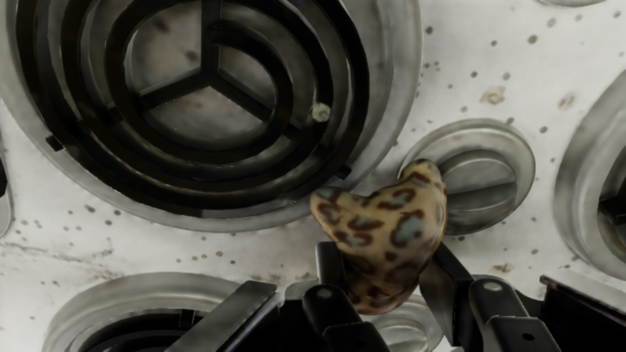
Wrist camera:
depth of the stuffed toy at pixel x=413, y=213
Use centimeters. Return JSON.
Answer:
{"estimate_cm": 14.6}
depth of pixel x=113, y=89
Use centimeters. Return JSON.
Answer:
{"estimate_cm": 13.3}
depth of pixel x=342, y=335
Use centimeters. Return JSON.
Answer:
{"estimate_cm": 9.7}
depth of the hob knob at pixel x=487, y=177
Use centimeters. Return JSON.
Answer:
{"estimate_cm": 16.7}
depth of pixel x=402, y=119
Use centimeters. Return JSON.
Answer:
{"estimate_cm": 15.2}
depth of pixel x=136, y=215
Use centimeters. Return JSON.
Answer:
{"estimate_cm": 17.0}
